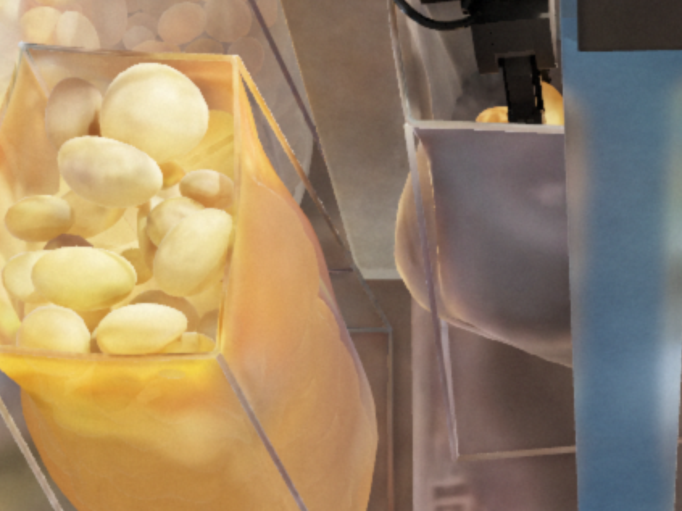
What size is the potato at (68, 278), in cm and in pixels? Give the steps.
Physical size ≈ 7.8 cm
Edges: (31, 278), (137, 278)
Size in the image = 137 - 31 = 106 px
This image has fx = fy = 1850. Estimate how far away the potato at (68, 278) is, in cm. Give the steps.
Distance = focal length × physical size / size in the image = 1850 × 7.8 / 106 = 136.1 cm
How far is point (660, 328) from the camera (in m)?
1.154
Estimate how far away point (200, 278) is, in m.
1.384
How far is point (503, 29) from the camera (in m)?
1.262
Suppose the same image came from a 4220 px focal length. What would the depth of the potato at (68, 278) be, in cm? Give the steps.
Distance = focal length × physical size / size in the image = 4220 × 7.8 / 106 = 310.5 cm
